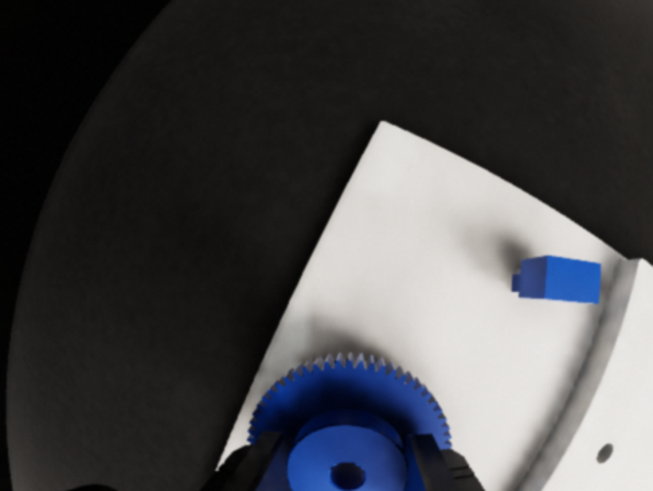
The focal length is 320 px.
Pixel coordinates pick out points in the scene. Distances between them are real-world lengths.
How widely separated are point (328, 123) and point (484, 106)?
0.064 meters

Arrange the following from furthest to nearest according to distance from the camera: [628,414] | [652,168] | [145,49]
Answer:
1. [145,49]
2. [652,168]
3. [628,414]

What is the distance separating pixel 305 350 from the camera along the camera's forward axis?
0.103 meters

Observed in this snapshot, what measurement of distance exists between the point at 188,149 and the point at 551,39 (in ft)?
0.604

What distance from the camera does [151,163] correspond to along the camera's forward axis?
0.410 ft

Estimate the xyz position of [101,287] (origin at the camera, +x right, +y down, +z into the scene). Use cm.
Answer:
(-10.1, 1.7, 12.1)

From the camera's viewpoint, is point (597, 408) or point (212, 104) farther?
point (212, 104)

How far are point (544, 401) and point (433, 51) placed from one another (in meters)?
0.150

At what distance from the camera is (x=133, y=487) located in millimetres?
108

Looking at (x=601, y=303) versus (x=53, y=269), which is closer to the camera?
(x=601, y=303)

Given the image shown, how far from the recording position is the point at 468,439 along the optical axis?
0.303 ft

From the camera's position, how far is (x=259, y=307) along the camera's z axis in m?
0.112

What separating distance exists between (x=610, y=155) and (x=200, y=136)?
0.603ft

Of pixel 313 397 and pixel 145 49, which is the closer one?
pixel 313 397

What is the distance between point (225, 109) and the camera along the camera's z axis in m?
0.124

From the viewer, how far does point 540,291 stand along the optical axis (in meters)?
0.074

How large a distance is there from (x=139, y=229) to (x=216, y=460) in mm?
99

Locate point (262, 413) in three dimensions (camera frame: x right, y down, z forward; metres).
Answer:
(-0.020, 0.049, 0.085)

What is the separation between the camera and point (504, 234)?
0.329ft

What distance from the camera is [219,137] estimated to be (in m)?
0.123

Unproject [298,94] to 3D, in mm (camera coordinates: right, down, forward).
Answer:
(-12, -61, 122)

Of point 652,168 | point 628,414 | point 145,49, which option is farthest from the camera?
point 145,49

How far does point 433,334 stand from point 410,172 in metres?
0.055
